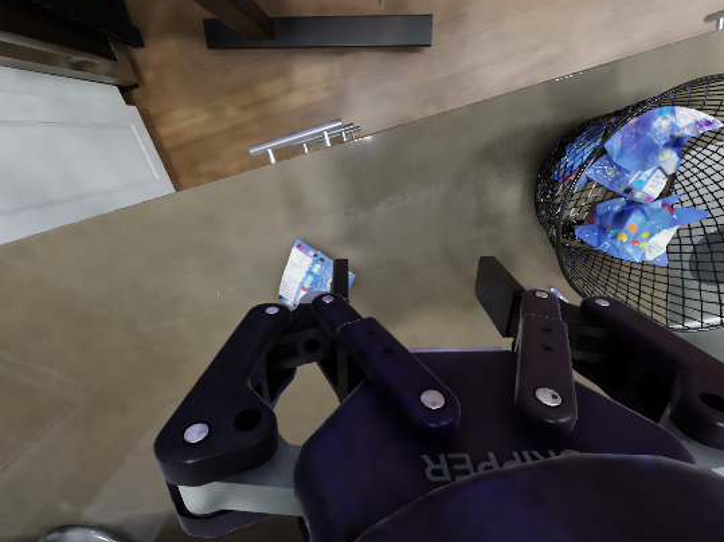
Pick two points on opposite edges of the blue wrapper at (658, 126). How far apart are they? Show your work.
True size ≈ 4.0 cm
Edges: (648, 110), (673, 151)
Apparent size = √((673 − 648)² + (151 − 110)²) = 48 px
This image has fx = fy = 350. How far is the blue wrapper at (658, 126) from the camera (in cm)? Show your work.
Depth = focal length × true size / apparent size = 350 × 4.0 / 48 = 29.2 cm
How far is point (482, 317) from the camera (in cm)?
39.4
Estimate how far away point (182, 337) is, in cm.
41.4
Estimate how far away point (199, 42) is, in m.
1.09
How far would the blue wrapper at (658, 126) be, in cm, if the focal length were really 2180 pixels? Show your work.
Depth = focal length × true size / apparent size = 2180 × 4.0 / 48 = 181.7 cm
